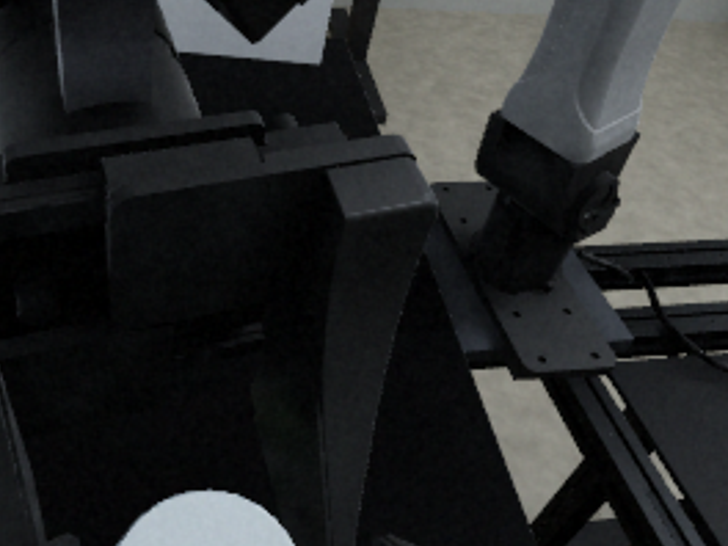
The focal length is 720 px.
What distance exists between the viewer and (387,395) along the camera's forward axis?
0.49m

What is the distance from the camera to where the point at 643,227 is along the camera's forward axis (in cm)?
196.6

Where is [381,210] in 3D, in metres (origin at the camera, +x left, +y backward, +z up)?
(-0.002, -0.133, 0.012)

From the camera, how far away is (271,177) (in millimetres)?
130

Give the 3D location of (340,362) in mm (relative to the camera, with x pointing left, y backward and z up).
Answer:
(7, -154, -18)

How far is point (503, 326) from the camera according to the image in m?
0.55

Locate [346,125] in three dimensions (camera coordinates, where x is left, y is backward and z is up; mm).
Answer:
(24, -695, 143)

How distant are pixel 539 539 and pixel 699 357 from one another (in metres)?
0.38

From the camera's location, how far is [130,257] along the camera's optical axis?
134mm

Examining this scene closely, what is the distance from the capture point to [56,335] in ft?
0.51

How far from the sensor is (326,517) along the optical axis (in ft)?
0.53

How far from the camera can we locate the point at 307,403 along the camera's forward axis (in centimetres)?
16.2

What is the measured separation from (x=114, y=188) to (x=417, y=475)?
367 mm

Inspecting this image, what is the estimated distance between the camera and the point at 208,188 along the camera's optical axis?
12.5 centimetres
